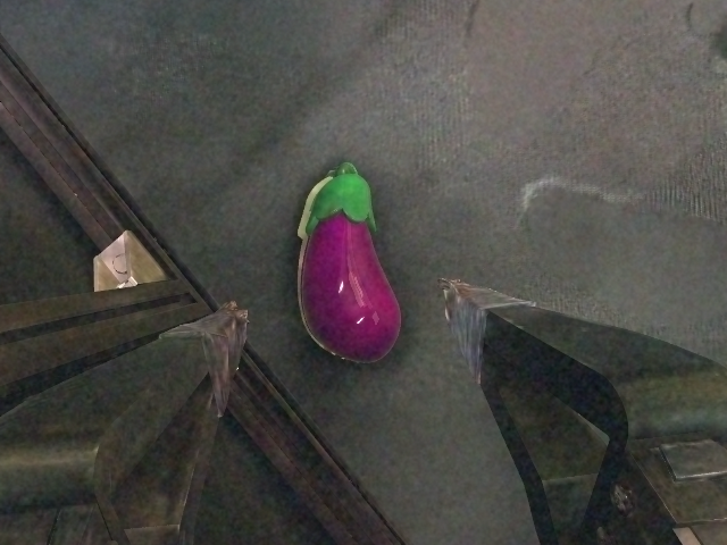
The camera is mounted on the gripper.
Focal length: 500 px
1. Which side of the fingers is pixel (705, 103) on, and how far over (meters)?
0.161 meters to the right.
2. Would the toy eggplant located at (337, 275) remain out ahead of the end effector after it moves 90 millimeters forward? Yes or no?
No.
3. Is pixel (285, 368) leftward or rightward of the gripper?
Left, as far as I can tell.
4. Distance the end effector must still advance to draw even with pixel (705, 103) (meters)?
0.083 meters forward.
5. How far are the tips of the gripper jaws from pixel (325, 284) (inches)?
I estimate 1.8 inches.
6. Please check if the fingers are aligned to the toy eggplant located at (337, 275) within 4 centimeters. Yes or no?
Yes.
